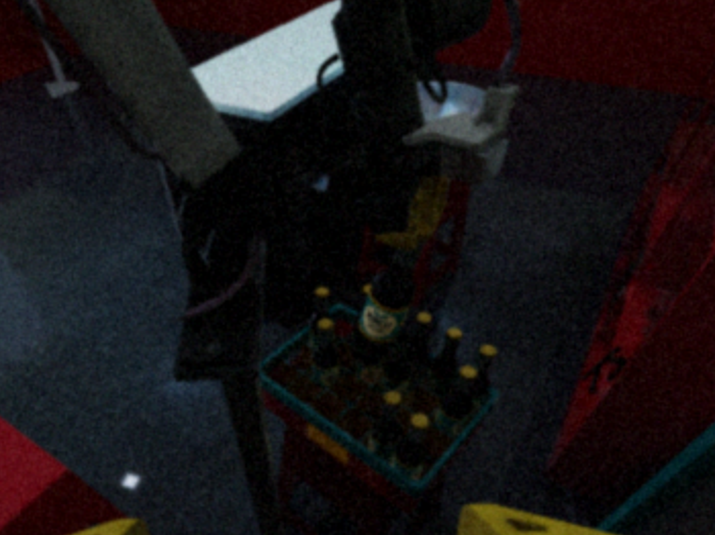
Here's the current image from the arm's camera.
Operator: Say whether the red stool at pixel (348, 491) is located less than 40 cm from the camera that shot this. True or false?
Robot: false
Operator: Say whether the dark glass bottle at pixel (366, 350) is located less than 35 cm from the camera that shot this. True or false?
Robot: false
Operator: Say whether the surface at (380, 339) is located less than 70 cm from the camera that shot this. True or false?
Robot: true
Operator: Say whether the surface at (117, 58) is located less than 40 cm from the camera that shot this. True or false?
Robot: true
